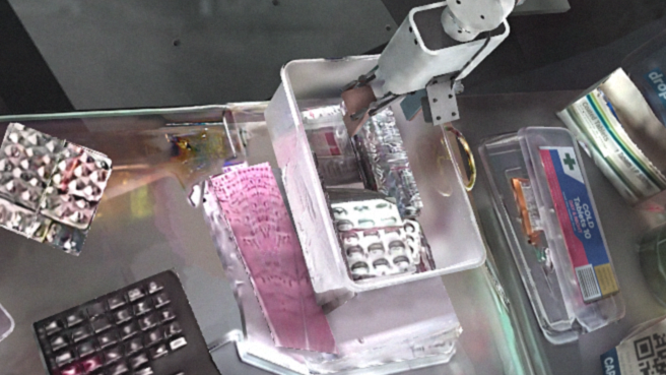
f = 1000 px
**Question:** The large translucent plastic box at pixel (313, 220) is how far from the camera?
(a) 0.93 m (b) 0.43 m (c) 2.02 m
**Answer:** a

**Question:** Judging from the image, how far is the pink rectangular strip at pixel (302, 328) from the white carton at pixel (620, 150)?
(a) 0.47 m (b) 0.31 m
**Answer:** a

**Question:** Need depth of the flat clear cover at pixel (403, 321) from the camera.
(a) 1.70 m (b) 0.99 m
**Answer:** b

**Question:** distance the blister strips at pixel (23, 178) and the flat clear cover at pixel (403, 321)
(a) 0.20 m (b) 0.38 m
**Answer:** b

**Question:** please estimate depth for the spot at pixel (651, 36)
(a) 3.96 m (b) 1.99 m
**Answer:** b

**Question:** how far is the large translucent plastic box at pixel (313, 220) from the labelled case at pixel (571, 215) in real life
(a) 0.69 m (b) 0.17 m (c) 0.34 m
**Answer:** c

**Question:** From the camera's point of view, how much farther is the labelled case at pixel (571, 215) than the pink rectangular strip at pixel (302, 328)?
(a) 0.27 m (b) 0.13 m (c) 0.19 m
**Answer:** c

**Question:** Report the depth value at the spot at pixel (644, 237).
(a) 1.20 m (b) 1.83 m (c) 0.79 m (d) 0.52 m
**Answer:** a

